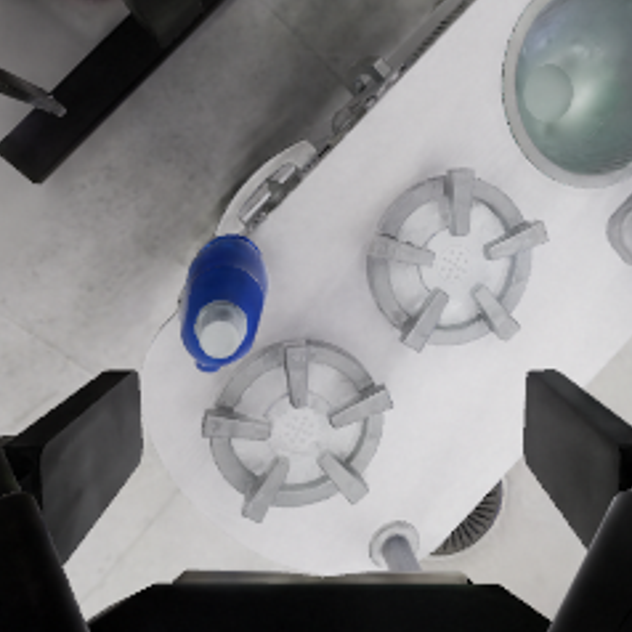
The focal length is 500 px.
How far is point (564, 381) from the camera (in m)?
0.100
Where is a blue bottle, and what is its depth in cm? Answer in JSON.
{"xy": [221, 274], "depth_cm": 26.2}
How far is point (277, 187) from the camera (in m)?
0.404
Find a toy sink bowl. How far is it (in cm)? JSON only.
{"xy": [588, 94], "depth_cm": 45.0}
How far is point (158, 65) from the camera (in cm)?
70.4
